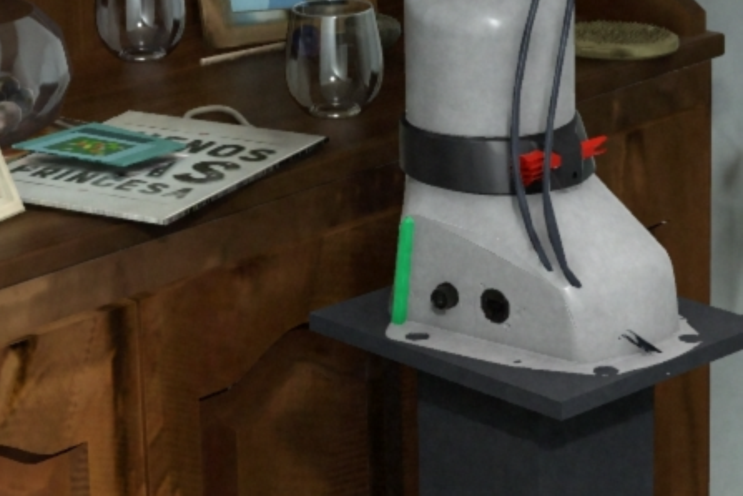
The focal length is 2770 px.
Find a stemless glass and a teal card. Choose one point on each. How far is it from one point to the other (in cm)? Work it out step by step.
Stemless glass: at (133, 14), depth ~ 250.7 cm
Teal card: at (62, 143), depth ~ 221.4 cm
Gap in the image plane ~ 12.2 cm
Depth gap = 250.7 - 221.4 = 29.3 cm
Straight-line distance = sqrt(gap in the image plane**2 + depth gap**2) = sqrt(12.2**2 + 29.3**2) = 31.7 cm
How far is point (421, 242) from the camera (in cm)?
179.5
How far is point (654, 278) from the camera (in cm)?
176.2
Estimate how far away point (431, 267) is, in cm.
179.4
